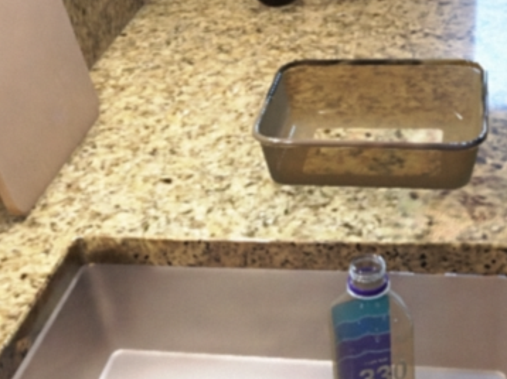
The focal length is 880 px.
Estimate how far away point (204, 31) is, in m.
1.17
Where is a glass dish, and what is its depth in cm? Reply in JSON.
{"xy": [458, 99], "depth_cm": 89.6}
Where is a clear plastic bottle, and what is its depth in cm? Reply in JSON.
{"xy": [376, 318], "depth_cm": 66.9}
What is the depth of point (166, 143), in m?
0.93
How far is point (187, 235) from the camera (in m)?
0.79
